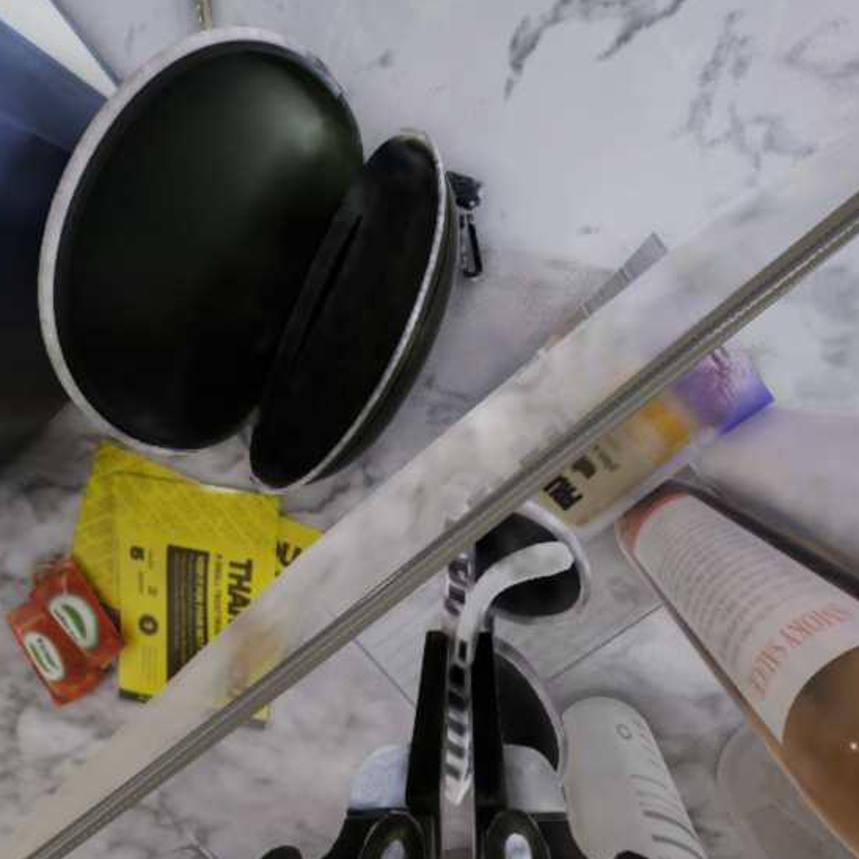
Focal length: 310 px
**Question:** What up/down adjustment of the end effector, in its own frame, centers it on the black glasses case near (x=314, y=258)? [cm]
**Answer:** up by 14

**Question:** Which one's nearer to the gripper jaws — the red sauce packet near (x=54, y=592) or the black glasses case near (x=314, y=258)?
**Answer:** black glasses case

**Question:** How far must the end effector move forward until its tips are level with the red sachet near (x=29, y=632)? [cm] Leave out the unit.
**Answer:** 7

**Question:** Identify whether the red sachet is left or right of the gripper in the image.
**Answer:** left

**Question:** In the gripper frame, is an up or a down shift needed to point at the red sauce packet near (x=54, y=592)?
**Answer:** down

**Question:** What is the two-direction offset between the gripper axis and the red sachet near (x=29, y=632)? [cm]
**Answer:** left by 27, down by 8

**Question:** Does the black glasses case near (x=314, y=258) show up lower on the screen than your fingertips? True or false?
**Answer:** false

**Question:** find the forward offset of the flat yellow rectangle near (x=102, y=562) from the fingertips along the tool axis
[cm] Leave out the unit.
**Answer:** 8

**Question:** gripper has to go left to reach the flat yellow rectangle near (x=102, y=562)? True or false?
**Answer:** true

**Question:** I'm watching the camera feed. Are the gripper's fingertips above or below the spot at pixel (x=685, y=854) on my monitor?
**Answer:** above

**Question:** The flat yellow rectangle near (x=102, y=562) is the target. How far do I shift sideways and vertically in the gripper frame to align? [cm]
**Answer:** left by 22, down by 4

